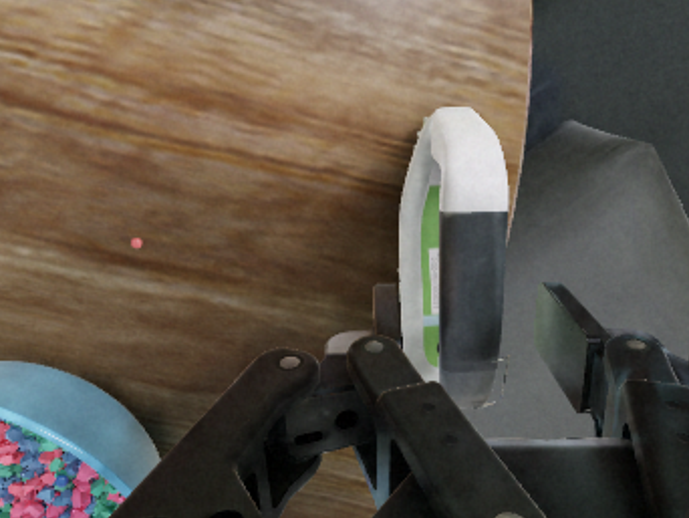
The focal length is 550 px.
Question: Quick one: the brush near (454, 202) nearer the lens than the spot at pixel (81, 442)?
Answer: Yes

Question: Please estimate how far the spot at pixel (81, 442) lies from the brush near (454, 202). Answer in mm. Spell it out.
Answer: One hundred forty-seven millimetres

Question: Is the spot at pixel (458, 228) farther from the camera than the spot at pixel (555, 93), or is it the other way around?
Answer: The spot at pixel (555, 93)

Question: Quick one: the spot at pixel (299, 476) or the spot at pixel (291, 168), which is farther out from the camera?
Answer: The spot at pixel (291, 168)

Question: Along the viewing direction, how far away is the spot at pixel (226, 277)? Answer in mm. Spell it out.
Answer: Two hundred thirty-six millimetres

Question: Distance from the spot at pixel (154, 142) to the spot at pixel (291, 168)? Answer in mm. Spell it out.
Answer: Fifty-four millimetres

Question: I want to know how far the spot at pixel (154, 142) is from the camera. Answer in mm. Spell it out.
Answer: Two hundred seventeen millimetres

